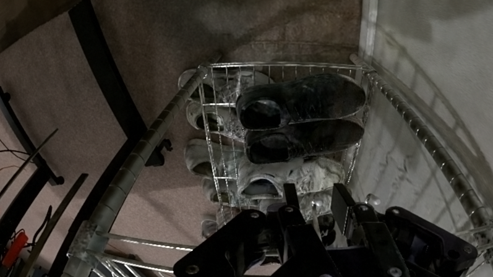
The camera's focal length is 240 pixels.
the black shoe near (273, 107) est. width	9.3 centimetres
range to the wire shelf rack near (488, 230)	14.2 centimetres
measured depth of the black shoe near (273, 107)	50.0 centimetres
